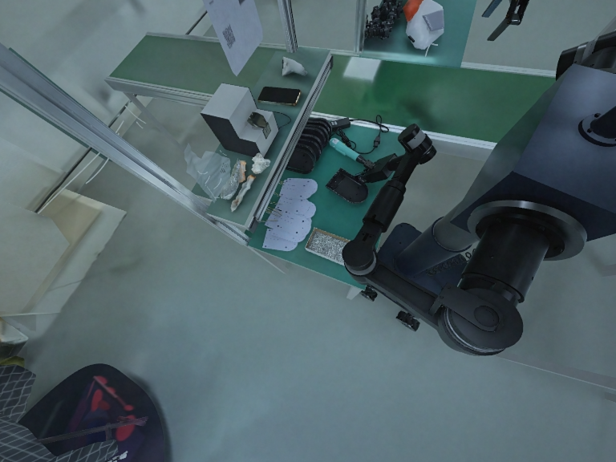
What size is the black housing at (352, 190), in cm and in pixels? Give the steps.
Actual size ~ 18.0 cm
Edges: (333, 177), (365, 199)
Apparent size = sqrt((365 - 333)**2 + (199 - 177)**2) = 39 px
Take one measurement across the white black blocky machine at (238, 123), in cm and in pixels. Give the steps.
Actual size ~ 15.9 cm
Edges: (220, 142), (256, 106)
Apparent size = sqrt((256 - 220)**2 + (142 - 106)**2) = 51 px
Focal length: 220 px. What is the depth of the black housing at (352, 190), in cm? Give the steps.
Distance from the camera = focal length * actual size / apparent size = 220 * 18.0 / 39 = 101.5 cm
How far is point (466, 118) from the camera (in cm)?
107.9
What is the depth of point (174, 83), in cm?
146.9
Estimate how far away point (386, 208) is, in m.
0.53
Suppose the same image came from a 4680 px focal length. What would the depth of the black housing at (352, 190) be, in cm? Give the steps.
Distance from the camera = focal length * actual size / apparent size = 4680 * 18.0 / 39 = 2160.0 cm
